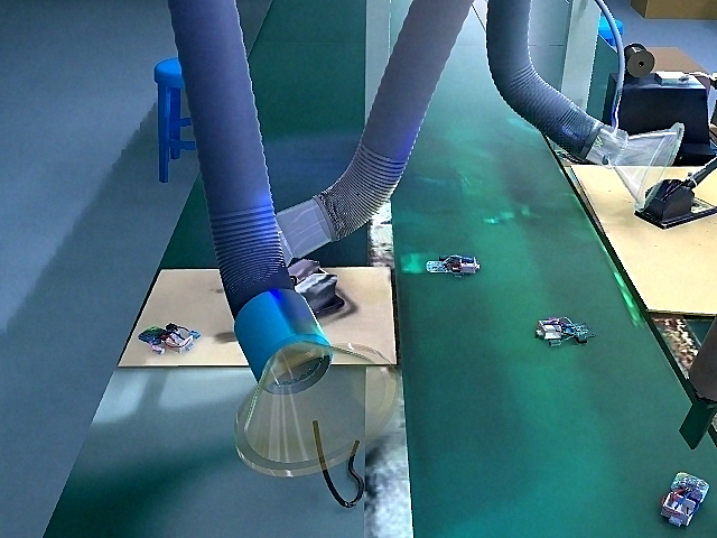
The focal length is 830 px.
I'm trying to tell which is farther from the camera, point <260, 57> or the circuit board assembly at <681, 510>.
point <260, 57>
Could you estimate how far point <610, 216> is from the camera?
1.57 m
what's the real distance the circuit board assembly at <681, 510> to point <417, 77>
0.63 m
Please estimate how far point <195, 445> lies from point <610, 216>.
0.93 m
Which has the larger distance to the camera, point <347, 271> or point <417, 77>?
point <347, 271>
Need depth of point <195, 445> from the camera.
1.03 m
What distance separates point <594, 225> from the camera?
1.58 m
